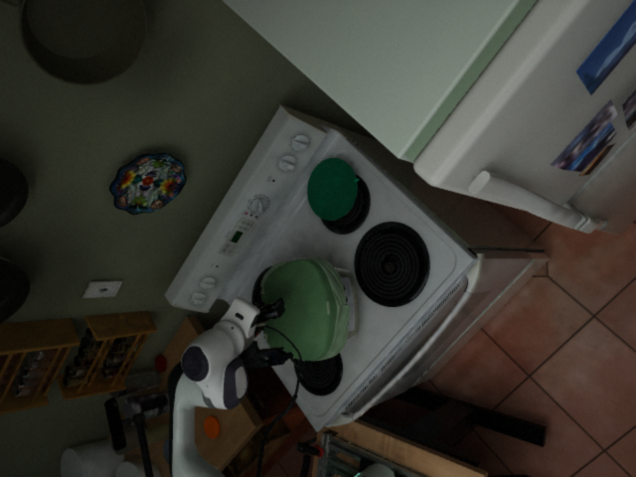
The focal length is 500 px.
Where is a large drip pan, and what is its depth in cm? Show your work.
Position in the image: (417, 241)
Opposite edges: (392, 221), (392, 307)
Span in pixels = 307 − 221 = 86 px
Physical span ≈ 24.6 cm
Distance from the camera = focal length × physical span ÷ span in pixels = 500 × 24.6 ÷ 86 = 143.0 cm
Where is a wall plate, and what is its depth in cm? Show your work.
Position in the image: (129, 192)
Opposite edges: (114, 204), (181, 161)
Span in pixels = √((181 − 114)² + (204 − 161)²) = 80 px
Physical span ≈ 21.5 cm
Distance from the camera = focal length × physical span ÷ span in pixels = 500 × 21.5 ÷ 80 = 134.4 cm
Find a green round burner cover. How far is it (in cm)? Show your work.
Position in the image: (332, 200)
Opposite edges: (322, 218), (342, 160)
Span in pixels = √((342 − 322)² + (218 − 160)²) = 61 px
Physical span ≈ 19.1 cm
Distance from the camera = focal length × physical span ÷ span in pixels = 500 × 19.1 ÷ 61 = 156.6 cm
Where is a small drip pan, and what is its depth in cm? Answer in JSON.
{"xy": [353, 228], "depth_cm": 153.0}
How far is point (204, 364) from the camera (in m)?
1.006
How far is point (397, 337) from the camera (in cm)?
142.8
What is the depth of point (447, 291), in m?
1.396
